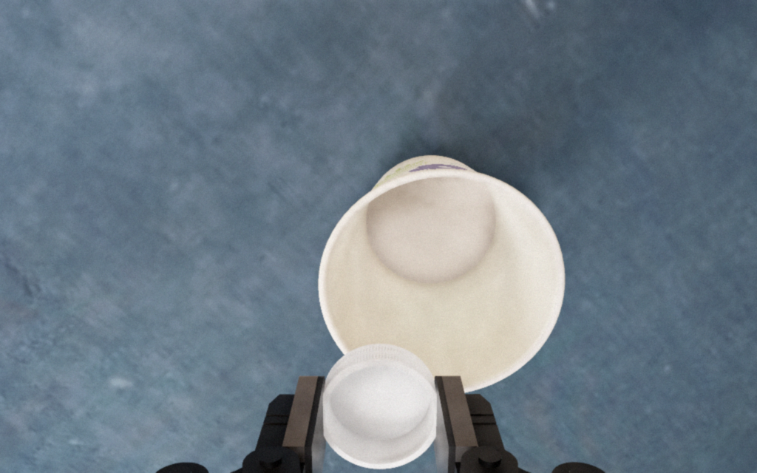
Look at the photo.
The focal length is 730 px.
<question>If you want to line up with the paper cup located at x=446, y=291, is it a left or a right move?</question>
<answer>Right.</answer>
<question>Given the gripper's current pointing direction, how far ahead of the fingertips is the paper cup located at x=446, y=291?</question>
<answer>104 mm.</answer>
